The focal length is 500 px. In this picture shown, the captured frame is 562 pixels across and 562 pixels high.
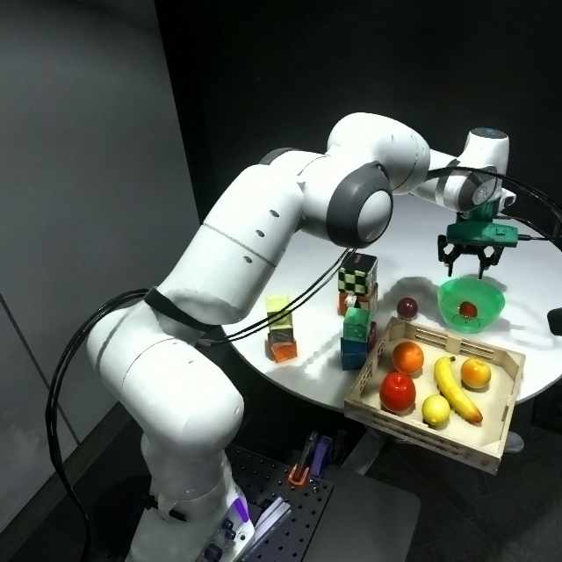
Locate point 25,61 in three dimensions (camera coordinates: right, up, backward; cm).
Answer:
(-71.0, 61.0, -139.3)

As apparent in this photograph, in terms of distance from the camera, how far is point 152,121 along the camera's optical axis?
1.91 meters

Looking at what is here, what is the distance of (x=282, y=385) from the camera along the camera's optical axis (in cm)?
112.8

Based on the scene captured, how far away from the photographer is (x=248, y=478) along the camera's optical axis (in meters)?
0.92

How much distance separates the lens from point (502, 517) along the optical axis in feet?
5.22

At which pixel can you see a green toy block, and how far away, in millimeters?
(354, 321), 1123 millimeters

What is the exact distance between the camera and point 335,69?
1807 mm

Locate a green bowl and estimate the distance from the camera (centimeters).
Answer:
[487, 306], 123.7 centimeters

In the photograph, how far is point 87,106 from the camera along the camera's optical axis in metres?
1.62

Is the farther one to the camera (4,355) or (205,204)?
(205,204)

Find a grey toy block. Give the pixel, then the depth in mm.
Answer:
(279, 336), 1135 mm

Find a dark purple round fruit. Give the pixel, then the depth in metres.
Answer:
(407, 311), 1.242 metres

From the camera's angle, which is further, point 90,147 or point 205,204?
point 205,204

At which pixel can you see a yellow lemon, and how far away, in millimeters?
(439, 413), 977 millimeters

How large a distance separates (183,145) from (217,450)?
177.1cm

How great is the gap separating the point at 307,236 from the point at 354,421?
0.77m

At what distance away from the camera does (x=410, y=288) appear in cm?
136.7

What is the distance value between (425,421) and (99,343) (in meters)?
0.68

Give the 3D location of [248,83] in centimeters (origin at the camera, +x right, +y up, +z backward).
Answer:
(-13.2, 78.8, -200.5)

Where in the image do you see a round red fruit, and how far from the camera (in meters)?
[396,394], 1.002 meters

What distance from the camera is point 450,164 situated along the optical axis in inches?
37.07

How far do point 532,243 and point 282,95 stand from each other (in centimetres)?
107.4

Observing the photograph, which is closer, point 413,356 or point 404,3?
point 413,356
